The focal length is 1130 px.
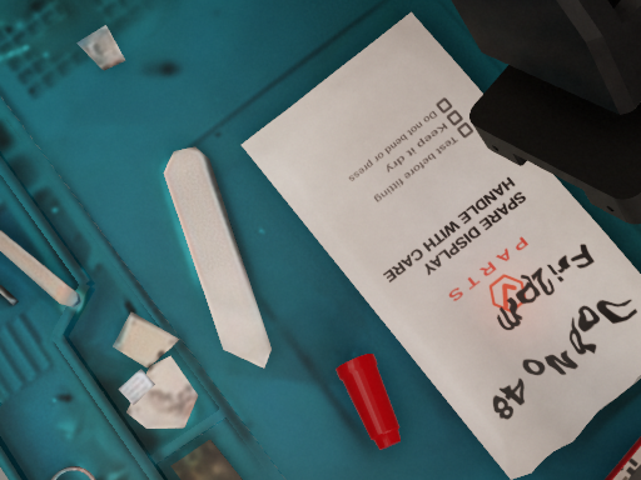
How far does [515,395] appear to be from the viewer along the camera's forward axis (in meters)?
0.433

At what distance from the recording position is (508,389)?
0.434 m

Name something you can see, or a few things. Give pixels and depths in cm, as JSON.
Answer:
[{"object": "small whitish square", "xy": [134, 393], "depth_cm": 45.5}, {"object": "thin beige stick", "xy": [43, 271], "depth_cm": 46.3}, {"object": "small whitish scrap", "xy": [107, 58], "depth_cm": 48.9}, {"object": "white packet", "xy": [496, 250], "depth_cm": 44.6}, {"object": "red marker cap", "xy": [376, 425], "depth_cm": 42.9}]

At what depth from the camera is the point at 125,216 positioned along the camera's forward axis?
1.558ft

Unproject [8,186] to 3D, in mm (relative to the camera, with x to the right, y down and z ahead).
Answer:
(-134, -23, 485)

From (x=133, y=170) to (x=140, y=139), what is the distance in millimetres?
14

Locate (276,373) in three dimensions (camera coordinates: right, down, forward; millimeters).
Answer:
(-18, 53, 452)

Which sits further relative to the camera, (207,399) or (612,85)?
(207,399)

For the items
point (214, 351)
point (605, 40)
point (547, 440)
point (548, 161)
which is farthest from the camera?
point (214, 351)

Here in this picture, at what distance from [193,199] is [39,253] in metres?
0.070

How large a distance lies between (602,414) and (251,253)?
153 millimetres

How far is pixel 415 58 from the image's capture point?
0.469 m

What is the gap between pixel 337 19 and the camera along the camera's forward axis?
483mm

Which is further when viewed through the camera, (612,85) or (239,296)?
(239,296)

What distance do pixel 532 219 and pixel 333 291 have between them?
84 millimetres

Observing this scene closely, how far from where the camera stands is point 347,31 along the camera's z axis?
1.578 feet

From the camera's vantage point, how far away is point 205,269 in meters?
0.463

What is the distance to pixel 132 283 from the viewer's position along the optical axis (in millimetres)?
466
